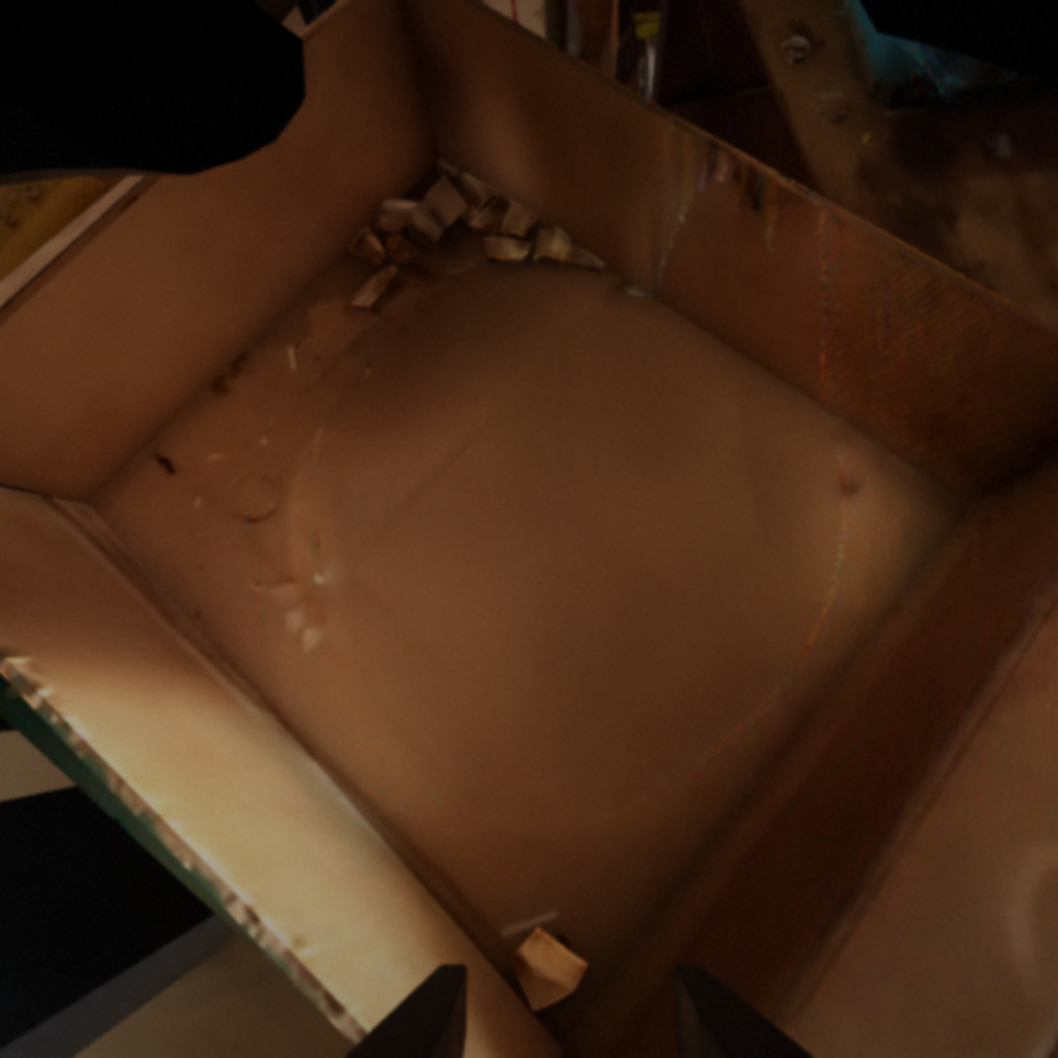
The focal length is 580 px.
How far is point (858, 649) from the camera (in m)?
0.19
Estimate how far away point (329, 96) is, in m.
0.20
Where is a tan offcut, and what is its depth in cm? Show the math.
Pixel: (540, 968)
Edge pixels: (515, 953), (569, 993)
Apparent span = √((569 - 515)² + (993 - 953)²) = 67 px
Real span ≈ 1.9 cm
Distance from the camera = focal length × real span / apparent span = 580 × 1.9 / 67 = 16.4 cm
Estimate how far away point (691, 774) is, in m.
0.19
